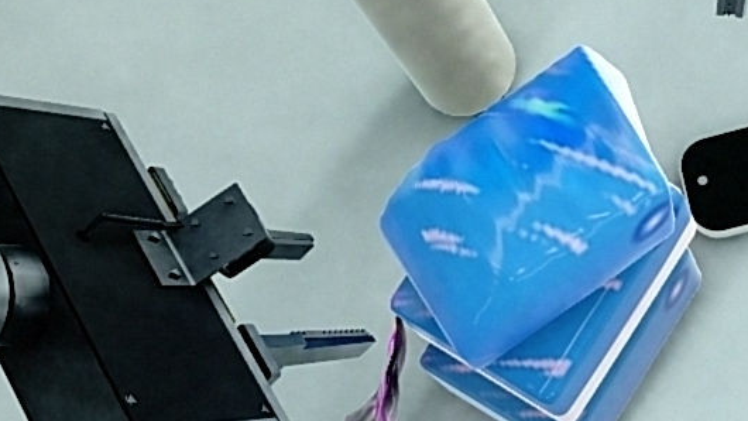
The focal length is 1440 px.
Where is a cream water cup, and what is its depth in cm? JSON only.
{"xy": [438, 58], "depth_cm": 82.3}
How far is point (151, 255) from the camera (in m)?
0.548
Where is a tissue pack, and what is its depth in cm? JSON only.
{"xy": [517, 255], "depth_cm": 66.7}
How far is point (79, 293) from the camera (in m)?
0.506
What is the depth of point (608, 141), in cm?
67.4
